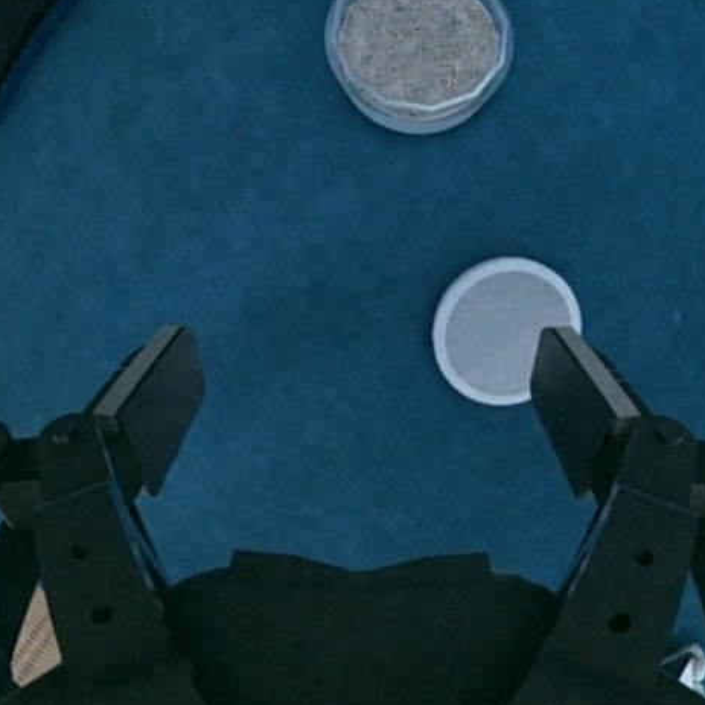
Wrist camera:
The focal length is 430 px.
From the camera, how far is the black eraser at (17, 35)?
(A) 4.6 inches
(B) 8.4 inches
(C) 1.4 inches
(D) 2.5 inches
A

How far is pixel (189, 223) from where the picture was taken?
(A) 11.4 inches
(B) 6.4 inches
B

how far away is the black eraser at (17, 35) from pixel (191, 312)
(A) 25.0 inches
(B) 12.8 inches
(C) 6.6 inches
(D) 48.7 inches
C

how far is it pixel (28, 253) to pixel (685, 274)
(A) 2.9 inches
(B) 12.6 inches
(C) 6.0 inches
B

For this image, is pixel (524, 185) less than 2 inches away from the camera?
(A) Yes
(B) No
B

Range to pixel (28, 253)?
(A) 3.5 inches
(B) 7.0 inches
B

